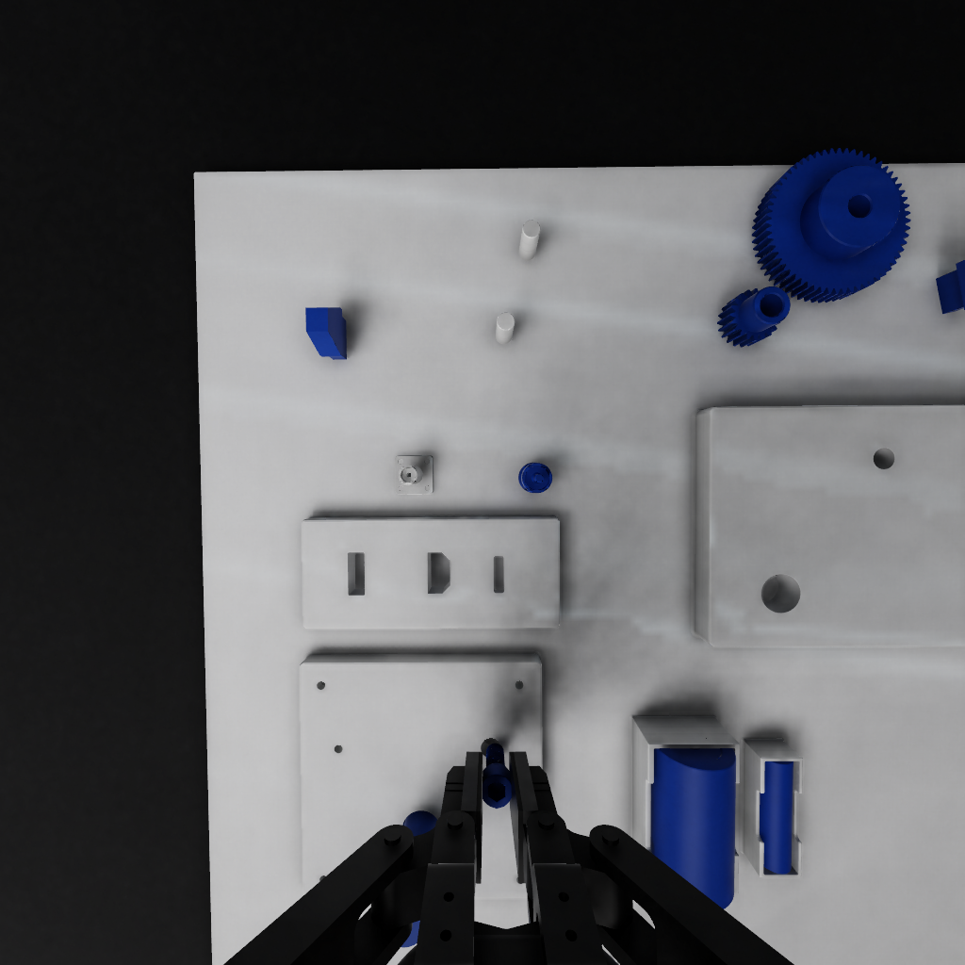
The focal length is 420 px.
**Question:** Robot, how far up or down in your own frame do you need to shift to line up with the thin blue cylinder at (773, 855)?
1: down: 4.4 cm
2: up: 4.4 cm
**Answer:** 1: down: 4.4 cm

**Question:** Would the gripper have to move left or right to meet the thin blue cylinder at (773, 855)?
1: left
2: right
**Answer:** 2: right

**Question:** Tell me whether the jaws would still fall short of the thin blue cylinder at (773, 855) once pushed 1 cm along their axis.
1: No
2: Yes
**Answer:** 2: Yes

